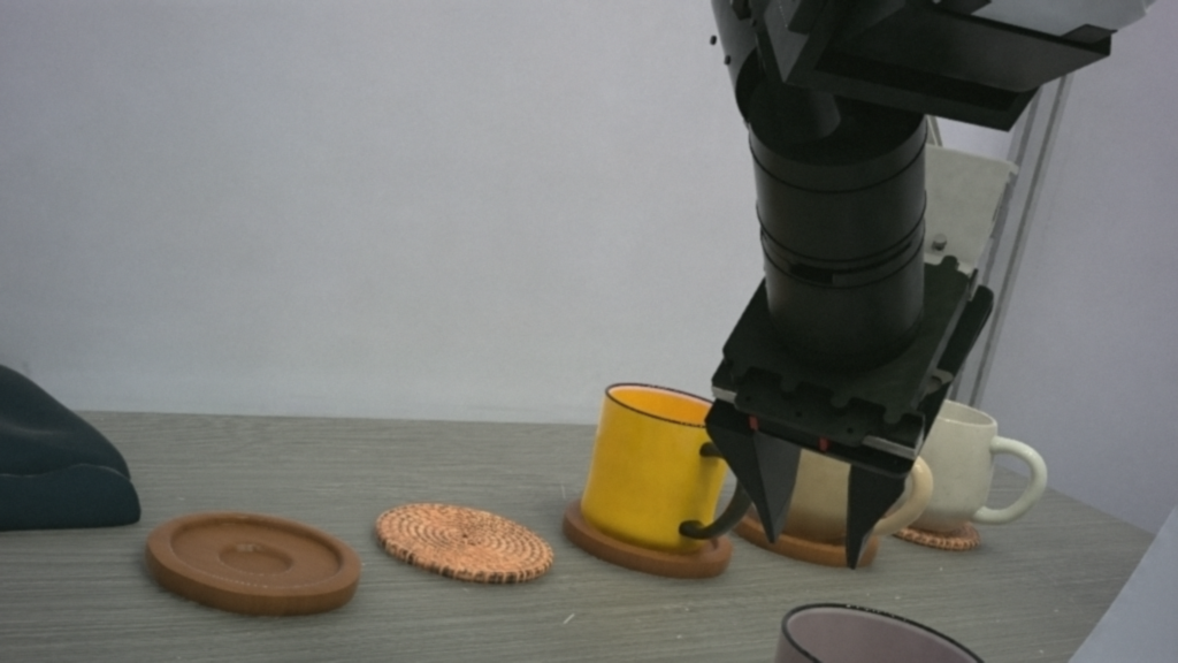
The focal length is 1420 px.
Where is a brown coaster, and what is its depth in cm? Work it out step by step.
Position in the image: (260, 558)
Endpoints: (144, 552), (359, 576)
Size in pixels = sqrt((359 - 144)^2 + (576 - 552)^2) = 216 px
True size ≈ 10.6 cm
Distance from the camera = focal length * true size / size in pixels = 1420 * 10.6 / 216 = 69.7 cm
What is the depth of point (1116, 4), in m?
0.37
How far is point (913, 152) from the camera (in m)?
0.45
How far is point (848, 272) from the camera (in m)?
0.48
